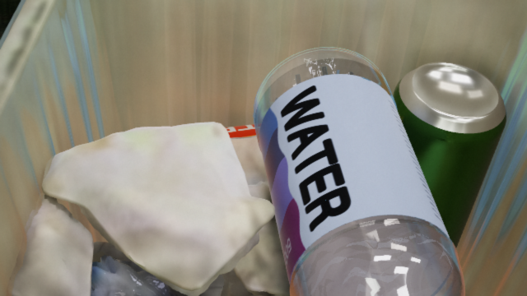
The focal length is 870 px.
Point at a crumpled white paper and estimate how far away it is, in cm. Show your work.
Pixel: (158, 186)
Opposite edges: (39, 208), (274, 208)
Size in pixels = 274 - 39 = 235 px
True size ~ 9.3 cm
Distance from the camera = focal length * true size / size in pixels = 870 * 9.3 / 235 = 34.4 cm
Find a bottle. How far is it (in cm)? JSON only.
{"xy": [381, 197], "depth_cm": 31.8}
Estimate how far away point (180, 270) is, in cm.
31.0
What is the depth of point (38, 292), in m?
0.318
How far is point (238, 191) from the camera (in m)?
0.341
